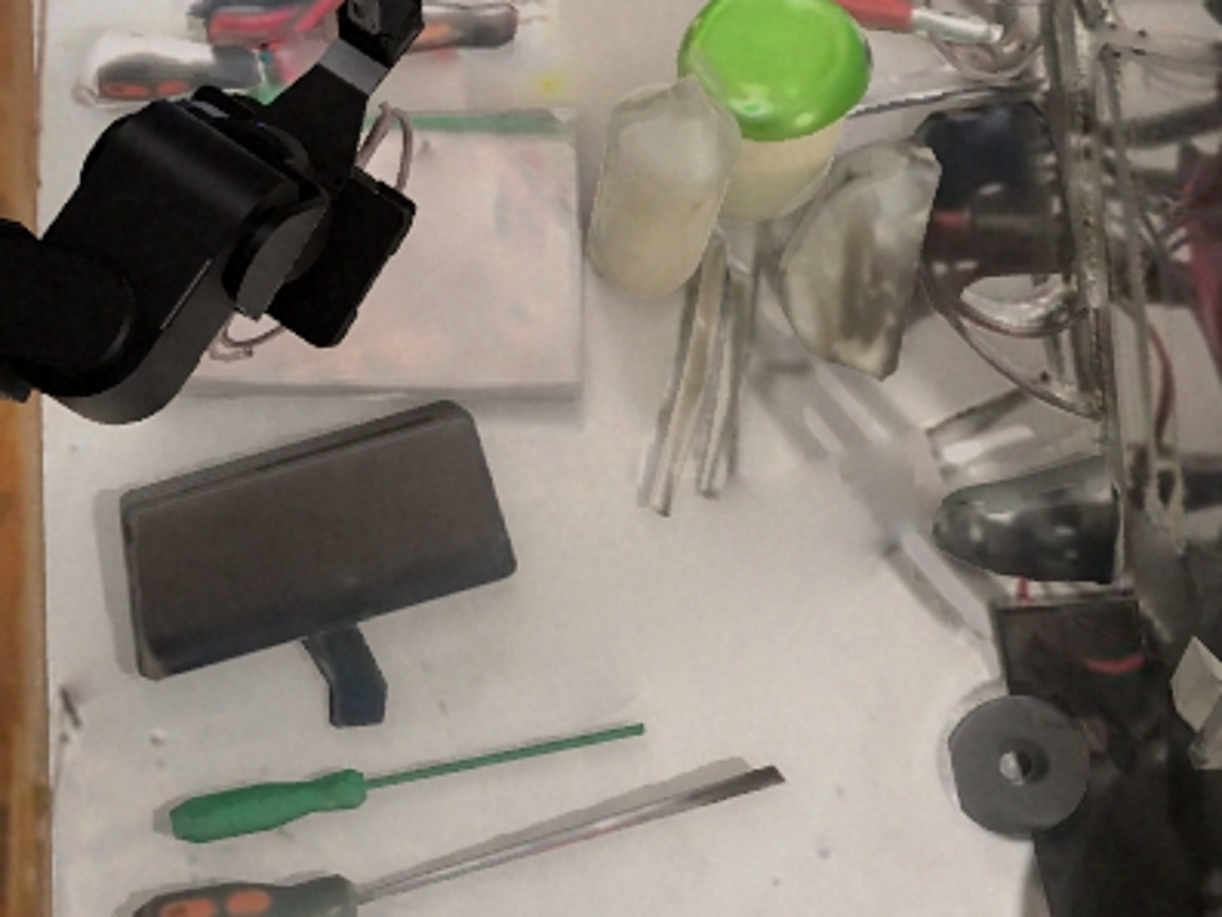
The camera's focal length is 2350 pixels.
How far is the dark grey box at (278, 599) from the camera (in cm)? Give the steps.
True size ≈ 17.1 cm
Edge pixels: (132, 641), (507, 534)
Size in the image = √((507 - 132)² + (641 - 534)²) = 390 px
Distance = focal length × true size / size in the image = 2350 × 17.1 / 390 = 103.0 cm
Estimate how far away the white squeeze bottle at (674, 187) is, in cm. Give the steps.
True size ≈ 5.9 cm
Edge pixels: (600, 173), (722, 196)
Size in the image = √((722 - 600)² + (196 - 173)²) = 124 px
Distance = focal length × true size / size in the image = 2350 × 5.9 / 124 = 111.8 cm
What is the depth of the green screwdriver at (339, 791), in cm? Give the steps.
True size ≈ 20.7 cm
Edge pixels: (172, 825), (645, 730)
Size in the image = √((645 - 172)² + (825 - 730)²) = 482 px
Distance = focal length × true size / size in the image = 2350 × 20.7 / 482 = 100.9 cm
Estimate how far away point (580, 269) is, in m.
1.113
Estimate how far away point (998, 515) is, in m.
1.067
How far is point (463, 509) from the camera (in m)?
1.047
